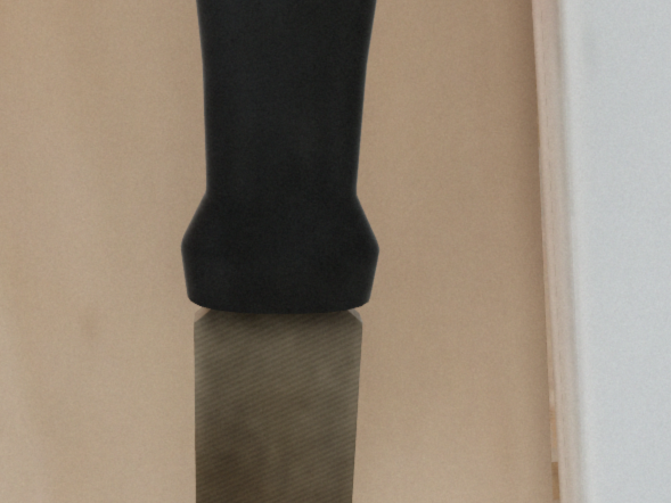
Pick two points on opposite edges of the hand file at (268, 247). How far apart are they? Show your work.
Real size ≈ 2.9 cm
Endpoints: (181, 247), (379, 247)
Apparent size = 379 − 181 = 198 px
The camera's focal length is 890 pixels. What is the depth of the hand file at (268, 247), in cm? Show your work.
Distance from the camera = focal length × real size / apparent size = 890 × 2.9 / 198 = 13.0 cm
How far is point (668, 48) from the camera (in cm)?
17.6
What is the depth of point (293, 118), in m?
0.120
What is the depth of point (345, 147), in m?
0.124
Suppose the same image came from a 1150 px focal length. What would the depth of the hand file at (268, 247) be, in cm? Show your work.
Distance from the camera = focal length × real size / apparent size = 1150 × 2.9 / 198 = 16.8 cm
